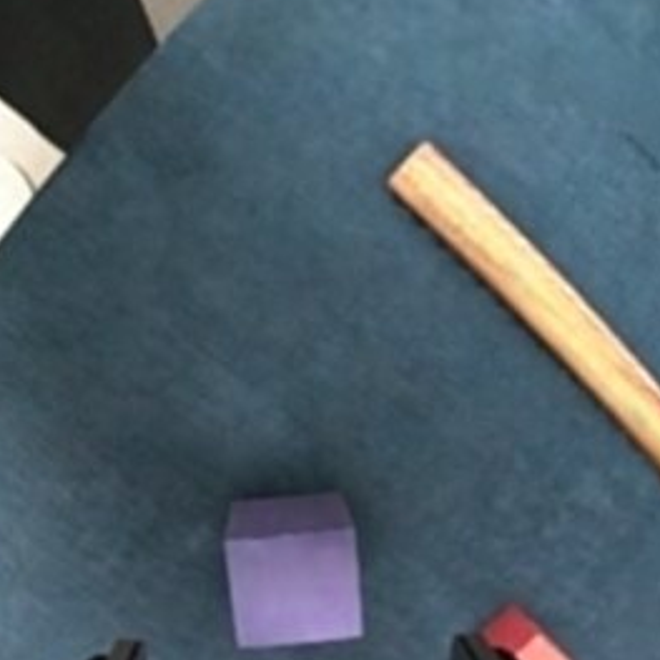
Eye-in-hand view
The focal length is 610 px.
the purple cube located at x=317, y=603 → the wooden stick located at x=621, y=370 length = 167 mm.
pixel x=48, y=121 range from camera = 455 mm.
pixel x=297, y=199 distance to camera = 269 mm.
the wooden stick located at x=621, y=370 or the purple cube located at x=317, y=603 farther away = The wooden stick.
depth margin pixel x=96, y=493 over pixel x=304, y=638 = 39 mm.
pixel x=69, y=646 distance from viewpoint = 266 mm.
